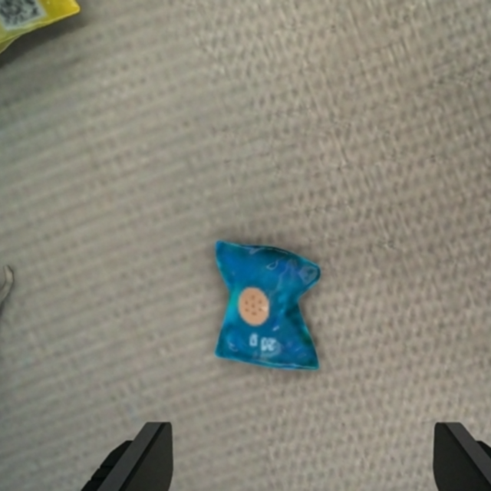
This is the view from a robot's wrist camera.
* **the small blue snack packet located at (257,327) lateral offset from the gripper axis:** 0.026 m to the left.
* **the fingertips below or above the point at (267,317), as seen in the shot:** Below.
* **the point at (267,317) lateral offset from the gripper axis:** 0.020 m to the left.
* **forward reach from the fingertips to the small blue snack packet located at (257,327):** 0.100 m.
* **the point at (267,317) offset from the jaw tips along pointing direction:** 0.098 m.
